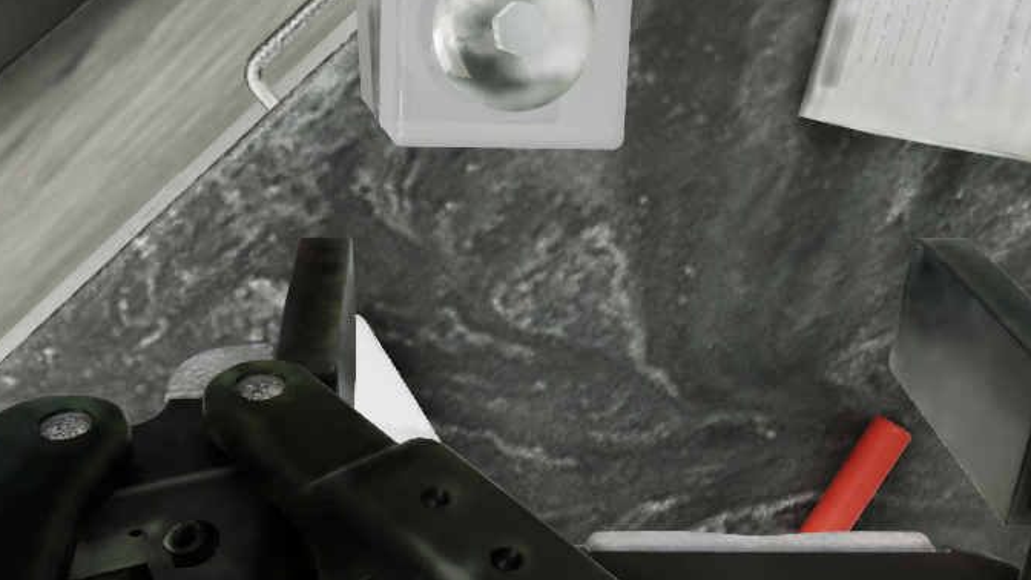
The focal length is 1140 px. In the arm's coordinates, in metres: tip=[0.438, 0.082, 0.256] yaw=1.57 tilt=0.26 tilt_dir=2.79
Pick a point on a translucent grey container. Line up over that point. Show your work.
Translucent grey container: pixel (556, 23)
Going straight down, the gripper lands at: (449, 138)
Gap right in the image ≈ 0.000 m
Gap up in the image ≈ 0.036 m
Image right, in the arm's axes = (cos(yaw), sin(yaw)) = (cos(1.57), sin(1.57)) = (0.001, 1.000)
Image up, in the arm's axes = (-sin(yaw), cos(yaw)) = (-1.000, 0.001)
Move = gap right × image right + gap up × image up = 0.000 × (0.001, 1.000) + 0.036 × (-1.000, 0.001) = (-0.036, 0.000) m
New position = tip + move = (0.438, 0.082) + (-0.036, 0.000) = (0.402, 0.082) m
Length of the move = √((-0.036)² + 0.000²) = 0.036 m
Lined up already (within 0.02 m)? 0.036 ≥ 0.02, so no
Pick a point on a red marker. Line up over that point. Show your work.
Red marker: pixel (863, 473)
Going straight down, the gripper lands at: (449, 138)
Gap right in the image ≈ 0.140 m
Gap up in the image ≈ -0.116 m
Image right, in the arm's axes = (cos(yaw), sin(yaw)) = (cos(1.57), sin(1.57)) = (0.001, 1.000)
Image up, in the arm's axes = (-sin(yaw), cos(yaw)) = (-1.000, 0.001)
Move = gap right × image right + gap up × image up = 0.140 × (0.001, 1.000) + (-0.116) × (-1.000, 0.001) = (0.116, 0.140) m
New position = tip + move = (0.438, 0.082) + (0.116, 0.140) = (0.554, 0.222) m
Length of the move = √(0.116² + 0.140²) = 0.182 m
Lined up already (within 0.02 m)? 0.182 ≥ 0.02, so no
